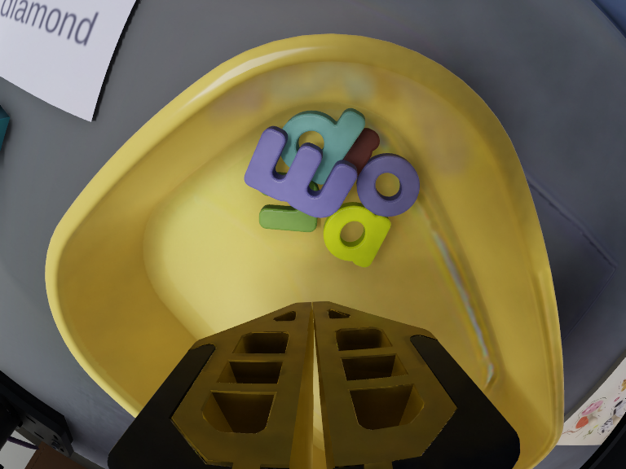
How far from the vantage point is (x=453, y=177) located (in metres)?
0.09

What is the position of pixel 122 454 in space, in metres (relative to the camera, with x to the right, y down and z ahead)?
(-0.026, 0.030, 0.031)

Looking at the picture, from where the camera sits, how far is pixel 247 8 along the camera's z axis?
0.336 ft

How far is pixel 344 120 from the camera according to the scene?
0.10 meters

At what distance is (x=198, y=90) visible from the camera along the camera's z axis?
58 mm

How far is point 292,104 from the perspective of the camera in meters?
0.10

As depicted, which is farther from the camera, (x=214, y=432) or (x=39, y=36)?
(x=39, y=36)

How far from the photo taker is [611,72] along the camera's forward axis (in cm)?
9.7

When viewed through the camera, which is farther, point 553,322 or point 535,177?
point 535,177

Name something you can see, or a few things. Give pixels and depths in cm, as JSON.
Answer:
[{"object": "animal puzzle board", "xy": [579, 437], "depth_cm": 20.5}]

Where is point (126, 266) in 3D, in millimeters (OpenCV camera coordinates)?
(-80, 14, 122)

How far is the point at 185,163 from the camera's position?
9.7cm

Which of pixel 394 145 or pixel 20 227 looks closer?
pixel 394 145

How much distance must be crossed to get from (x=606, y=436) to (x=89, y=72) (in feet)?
1.84

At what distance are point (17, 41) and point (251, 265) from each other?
0.603 ft

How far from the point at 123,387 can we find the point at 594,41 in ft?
0.86

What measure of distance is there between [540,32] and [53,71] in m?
0.23

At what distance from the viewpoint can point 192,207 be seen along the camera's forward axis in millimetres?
132
